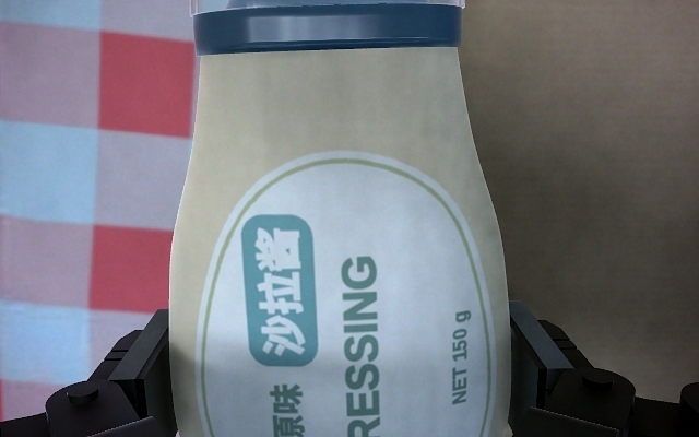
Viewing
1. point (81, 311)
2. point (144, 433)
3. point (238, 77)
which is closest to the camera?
point (144, 433)

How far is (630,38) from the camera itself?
0.256 meters

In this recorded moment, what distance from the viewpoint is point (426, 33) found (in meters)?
0.107

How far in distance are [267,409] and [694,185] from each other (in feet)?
0.761

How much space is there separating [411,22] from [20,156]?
218 mm

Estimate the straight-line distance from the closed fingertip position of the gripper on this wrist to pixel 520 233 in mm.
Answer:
146

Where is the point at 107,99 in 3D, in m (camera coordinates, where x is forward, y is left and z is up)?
(0.259, 0.101, 0.049)

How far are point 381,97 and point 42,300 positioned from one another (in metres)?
0.232

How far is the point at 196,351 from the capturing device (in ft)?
0.395

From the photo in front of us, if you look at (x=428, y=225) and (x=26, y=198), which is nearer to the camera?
(x=428, y=225)

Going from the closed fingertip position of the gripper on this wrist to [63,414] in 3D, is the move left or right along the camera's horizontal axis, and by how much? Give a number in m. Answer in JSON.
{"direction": "left", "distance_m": 0.044}

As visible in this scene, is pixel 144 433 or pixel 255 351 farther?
pixel 255 351

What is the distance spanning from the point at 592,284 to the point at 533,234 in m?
0.037

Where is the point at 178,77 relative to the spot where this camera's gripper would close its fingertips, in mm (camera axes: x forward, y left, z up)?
(104, 69, 88)

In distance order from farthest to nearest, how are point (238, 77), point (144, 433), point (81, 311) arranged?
point (81, 311), point (238, 77), point (144, 433)

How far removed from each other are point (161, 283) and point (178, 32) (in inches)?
4.30

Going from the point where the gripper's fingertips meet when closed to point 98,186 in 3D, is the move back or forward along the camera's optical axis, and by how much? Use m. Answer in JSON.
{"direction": "forward", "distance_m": 0.114}

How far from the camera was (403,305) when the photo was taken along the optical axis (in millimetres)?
114

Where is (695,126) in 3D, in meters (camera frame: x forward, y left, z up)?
(0.265, -0.148, 0.039)

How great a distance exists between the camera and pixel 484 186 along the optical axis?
121mm

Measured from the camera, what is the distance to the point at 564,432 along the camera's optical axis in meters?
0.084

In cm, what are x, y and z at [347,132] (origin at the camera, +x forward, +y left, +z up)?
(10.8, 0.0, 1.5)

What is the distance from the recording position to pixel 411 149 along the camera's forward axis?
11.0cm

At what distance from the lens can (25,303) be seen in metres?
0.279

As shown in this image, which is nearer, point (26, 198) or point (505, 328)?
point (505, 328)

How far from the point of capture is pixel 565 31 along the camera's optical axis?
0.834ft

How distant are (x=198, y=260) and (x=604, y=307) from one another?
0.225 m
